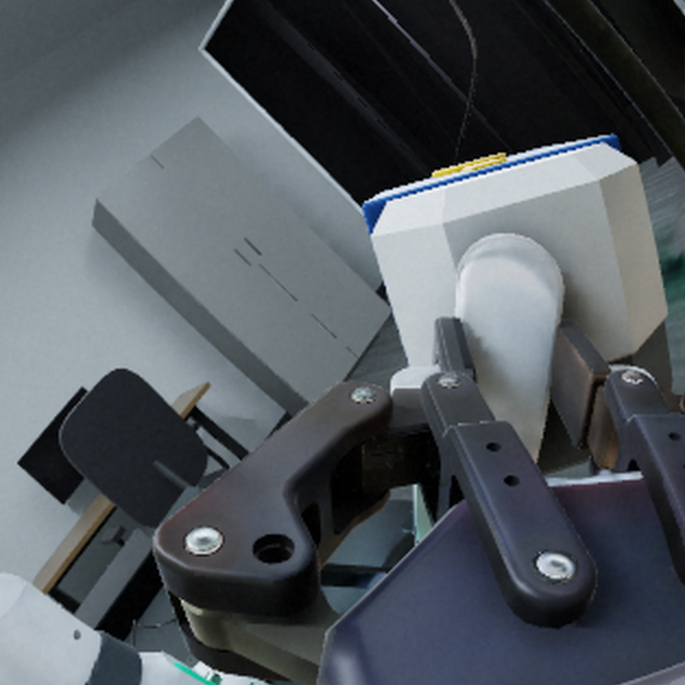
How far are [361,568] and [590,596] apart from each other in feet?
1.454

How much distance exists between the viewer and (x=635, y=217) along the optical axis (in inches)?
6.36

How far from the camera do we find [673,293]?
1.595 meters

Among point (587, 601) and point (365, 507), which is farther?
point (365, 507)

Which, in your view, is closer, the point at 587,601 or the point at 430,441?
the point at 587,601

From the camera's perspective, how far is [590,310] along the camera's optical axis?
0.158 meters

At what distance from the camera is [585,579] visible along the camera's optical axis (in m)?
0.062

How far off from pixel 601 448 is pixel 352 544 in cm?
50.4

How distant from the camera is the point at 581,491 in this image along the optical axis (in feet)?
0.281

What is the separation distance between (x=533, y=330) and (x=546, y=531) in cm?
9.1

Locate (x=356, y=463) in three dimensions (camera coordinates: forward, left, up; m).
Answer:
(0.113, -0.003, -0.024)

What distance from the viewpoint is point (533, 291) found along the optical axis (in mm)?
149

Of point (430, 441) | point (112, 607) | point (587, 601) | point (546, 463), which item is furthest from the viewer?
point (112, 607)

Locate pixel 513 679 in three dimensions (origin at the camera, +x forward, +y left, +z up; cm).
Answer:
(5.6, -1.8, -4.0)

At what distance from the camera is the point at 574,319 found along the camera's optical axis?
0.159 m

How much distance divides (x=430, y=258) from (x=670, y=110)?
14.36 inches

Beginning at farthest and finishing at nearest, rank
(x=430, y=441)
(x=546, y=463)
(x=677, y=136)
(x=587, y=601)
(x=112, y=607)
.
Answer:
(x=112, y=607) → (x=677, y=136) → (x=546, y=463) → (x=430, y=441) → (x=587, y=601)

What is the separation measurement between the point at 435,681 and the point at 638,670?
2.4 centimetres

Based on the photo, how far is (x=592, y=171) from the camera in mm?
149

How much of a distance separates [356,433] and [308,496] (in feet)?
0.055

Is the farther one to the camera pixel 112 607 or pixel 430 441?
pixel 112 607

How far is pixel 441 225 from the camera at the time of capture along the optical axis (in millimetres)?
156

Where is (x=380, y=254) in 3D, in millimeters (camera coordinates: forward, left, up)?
(182, -12, 29)
